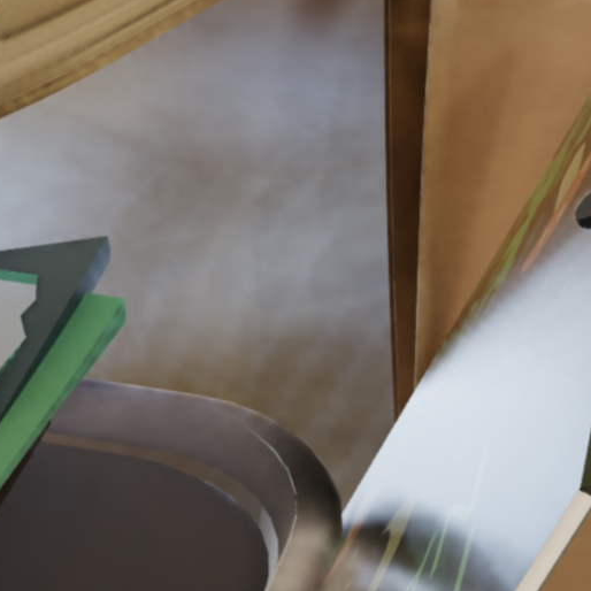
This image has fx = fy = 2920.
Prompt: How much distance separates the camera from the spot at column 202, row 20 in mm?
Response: ~1092 mm

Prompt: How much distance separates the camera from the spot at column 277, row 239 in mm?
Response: ~973 mm

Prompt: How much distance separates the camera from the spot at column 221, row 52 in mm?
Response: ~1073 mm

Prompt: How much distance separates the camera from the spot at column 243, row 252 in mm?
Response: ~967 mm

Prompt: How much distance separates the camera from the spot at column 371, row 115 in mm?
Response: ~1034 mm

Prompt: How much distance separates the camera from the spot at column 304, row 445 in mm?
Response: ~698 mm

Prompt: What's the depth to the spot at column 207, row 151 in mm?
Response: ~1018 mm

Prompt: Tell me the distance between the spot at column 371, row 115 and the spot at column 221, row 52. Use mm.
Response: ~71 mm

